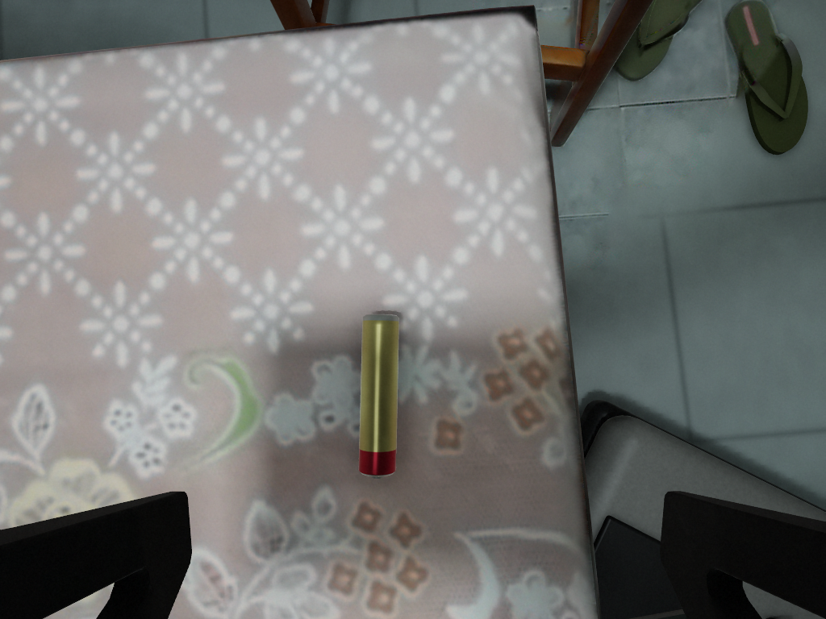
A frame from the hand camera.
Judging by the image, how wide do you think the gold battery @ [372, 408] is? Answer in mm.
10 mm.
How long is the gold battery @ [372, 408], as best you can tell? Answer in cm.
4.4 cm.
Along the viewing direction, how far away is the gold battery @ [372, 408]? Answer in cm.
13.4 cm.
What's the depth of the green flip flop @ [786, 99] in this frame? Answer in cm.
91.3 cm.
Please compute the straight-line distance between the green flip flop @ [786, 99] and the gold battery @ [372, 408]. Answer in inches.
44.1 in.
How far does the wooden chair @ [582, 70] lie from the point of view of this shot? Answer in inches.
28.5 in.
